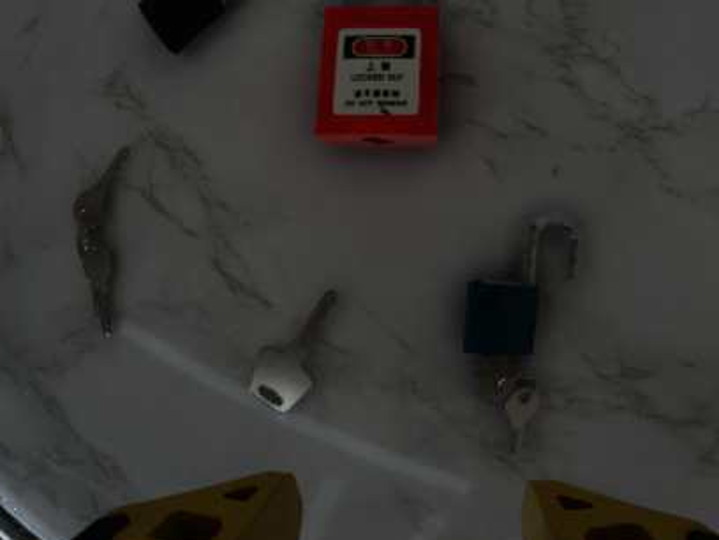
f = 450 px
Estimate the camera's range to the point at (314, 417). Use centimeters. Digits only.
=> 16.7
Report the depth value at the black padlock at (184, 9). Use centimeters. Digits only.
=> 14.8
How much distance separates the camera from the keys at (97, 193), in centimeters? Digits only.
=> 16.8
Camera-to-point at (362, 202) range, in centimeters? Digits only.
=> 15.7
How far away does the point at (559, 239) sit from the point where this was shot, in centimeters? Digits only.
=> 14.9
what depth is the red padlock at (378, 46) at
Use centimeters. Digits only.
=> 13.1
